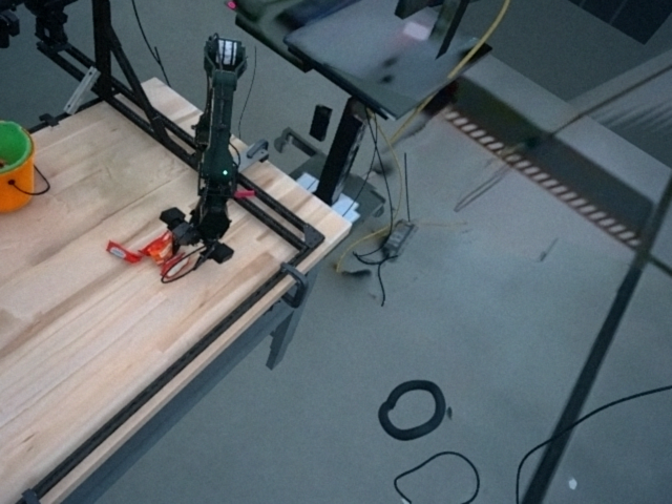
Query: I'm wondering how far the red candy at column 134, row 258 is from point column 298, row 263. Reply in plain English.
Result: The distance is about 0.38 m.
Query: How far off is the orange halloween bucket at column 22, row 177 from whoever took this picture? Reply in plain English.
Result: I'd say 1.27 m.
Query: How far into the scene is point column 34, row 356, counting from the camera? Reply in plain English.
Result: Roughly 1.14 m.
Query: Tell me how far into the scene the orange candy at column 166, row 247 sits, measured from the camera. Reply in plain English.
Result: 1.33 m or so.
Query: What is the distance between the camera and the red candy at column 134, row 258? Reply in plain English.
Result: Looks like 1.32 m.
Query: Which of point column 281, row 356 and point column 102, row 276 is at the greater distance from the camera? Reply in plain English.
Result: Farther: point column 281, row 356
Query: Measure point column 176, row 396 to the orange candy at column 166, row 247, straight line. Reply in plain English.
Result: Just about 0.38 m.
